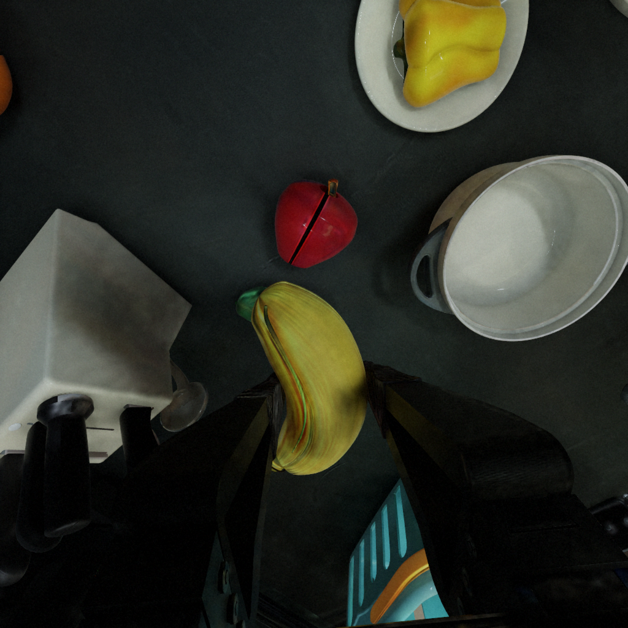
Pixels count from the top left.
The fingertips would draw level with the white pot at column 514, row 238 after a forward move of 13.4 cm.
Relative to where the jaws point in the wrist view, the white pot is 2.1 cm up.
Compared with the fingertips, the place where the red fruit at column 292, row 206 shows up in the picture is higher.
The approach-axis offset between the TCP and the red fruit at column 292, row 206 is 9.4 cm.
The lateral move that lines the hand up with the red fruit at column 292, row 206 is 1.1 cm left.
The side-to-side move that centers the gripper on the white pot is 15.5 cm right.
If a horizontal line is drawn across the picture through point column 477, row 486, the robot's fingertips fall above it.
